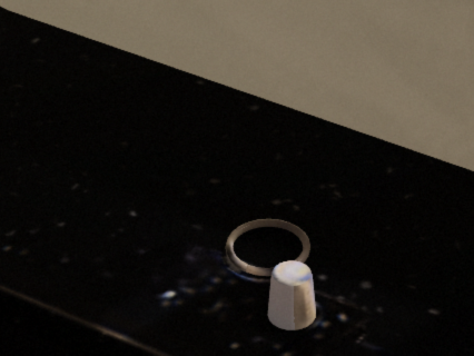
What size is the white cap seen at (x=286, y=308) along its longest edge? Roughly is fine.
Answer: roughly 2 cm
Checking: how far is the thin ring seen at (x=277, y=221) from my camera right now? Roughly is fine.
Answer: roughly 73 cm
Does the width of the white cap seen at (x=286, y=308) exceed 4 cm? Yes or no?
Answer: no
How far back from the lens is the white cap seen at (x=286, y=308)? Roughly is fine.
Answer: roughly 68 cm
